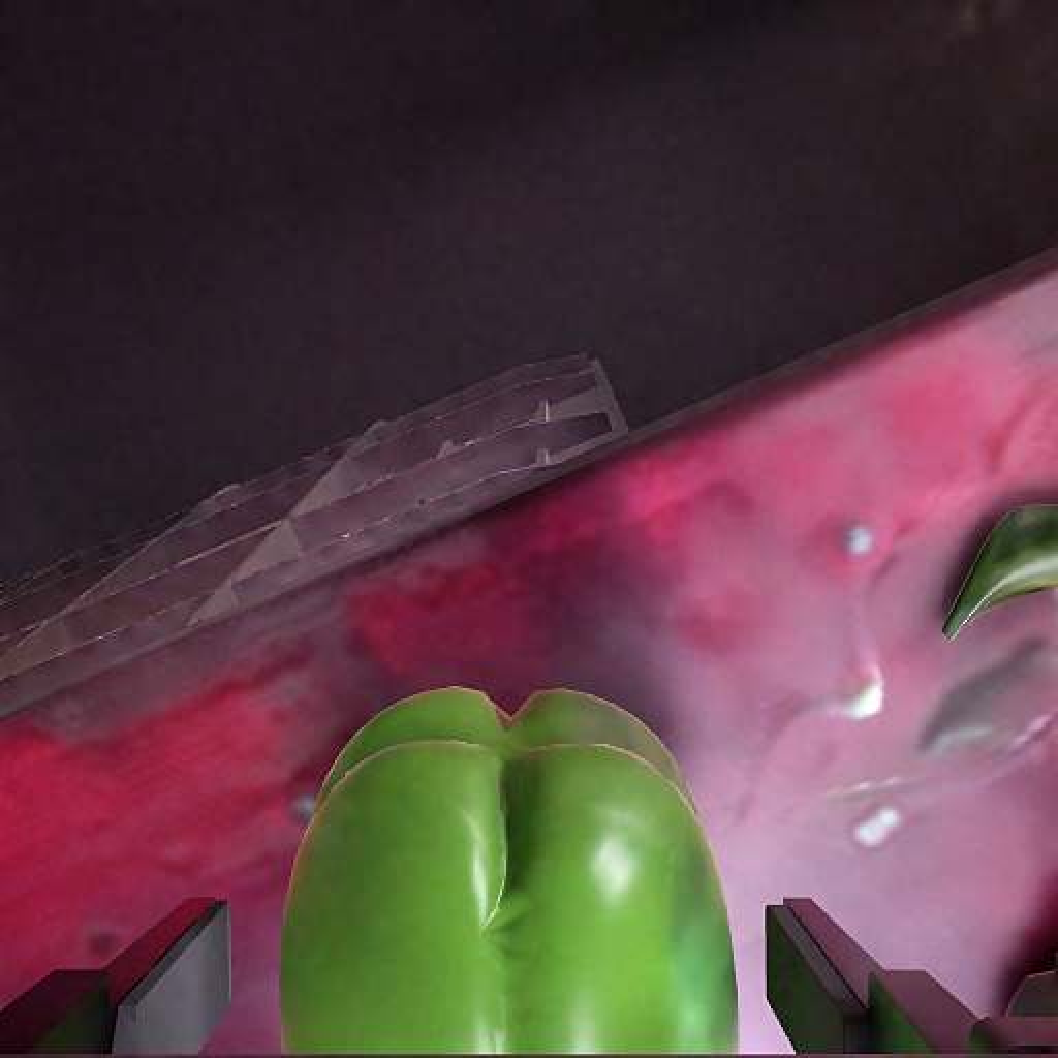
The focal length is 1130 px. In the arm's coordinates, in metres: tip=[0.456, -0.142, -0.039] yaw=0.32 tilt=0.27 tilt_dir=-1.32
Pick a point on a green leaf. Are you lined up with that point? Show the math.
Green leaf: pixel (1009, 565)
Where the gripper would land: (506, 851)
Error right in the picture ≈ 0.081 m
Error up in the picture ≈ 0.053 m
Picture right, in the arm's axes = (cos(yaw), sin(yaw)) = (cos(0.32), sin(0.32)) = (0.949, 0.315)
Picture up, in the arm's axes = (-sin(yaw), cos(yaw)) = (-0.315, 0.949)
Move = error right · picture right + error up · picture up = 0.081 · (0.949, 0.315) + 0.053 · (-0.315, 0.949) = (0.060, 0.076) m
New position = tip + move = (0.456, -0.142) + (0.060, 0.076) = (0.516, -0.066) m
Length of the move = √(0.060² + 0.076²) = 0.097 m
Lined up (within 0.02 m)? 0.097 ≥ 0.02, so no
